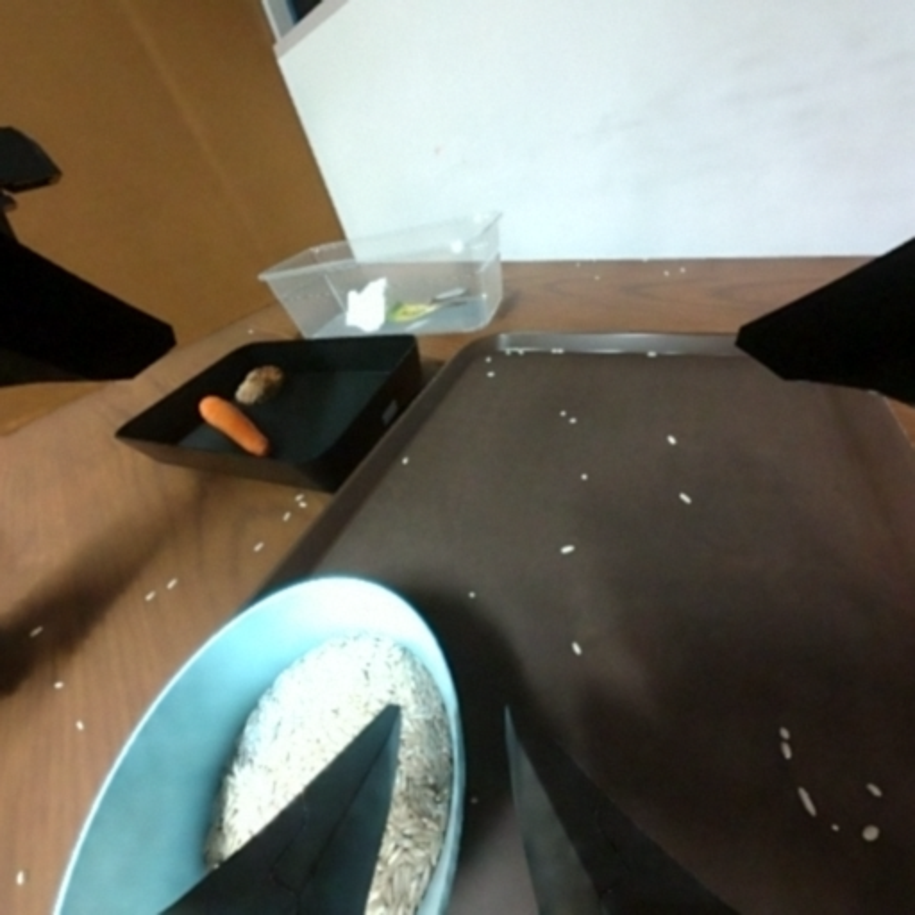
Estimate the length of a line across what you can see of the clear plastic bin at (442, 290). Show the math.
True span ≈ 30.2 cm
Edges: (286, 310), (499, 267)
Span in the image = √((499 - 286)² + (310 - 267)²) = 217 px
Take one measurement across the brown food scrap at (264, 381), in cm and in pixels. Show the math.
True span ≈ 5.8 cm
Edges: (247, 405), (275, 368)
Span in the image = √((275 - 247)² + (405 - 368)²) = 46 px
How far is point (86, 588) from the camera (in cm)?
23.6
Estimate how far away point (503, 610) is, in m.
0.160
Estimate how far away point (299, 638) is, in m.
0.151
